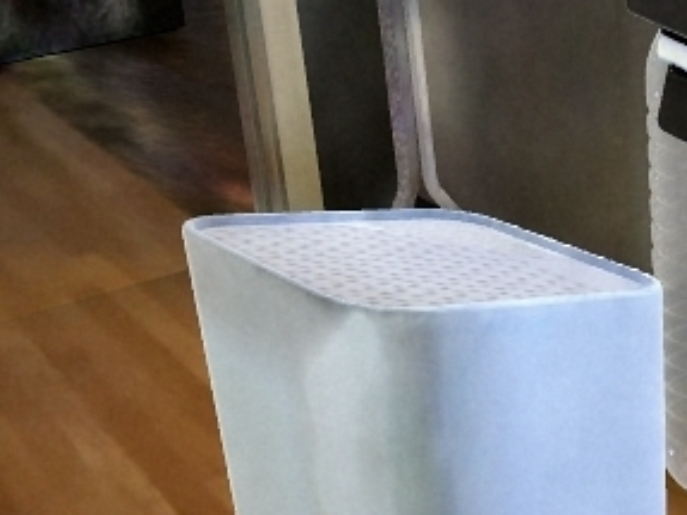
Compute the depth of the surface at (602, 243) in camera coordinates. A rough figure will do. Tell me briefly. The surface at (602, 243) lies at roughly 209cm from the camera.
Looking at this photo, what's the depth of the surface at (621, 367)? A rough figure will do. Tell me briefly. From where the picture was taken, the surface at (621, 367) is about 39cm away.
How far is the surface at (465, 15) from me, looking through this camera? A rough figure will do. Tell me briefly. The estimated depth of the surface at (465, 15) from the camera is 231cm.
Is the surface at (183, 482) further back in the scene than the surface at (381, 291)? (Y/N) Y.
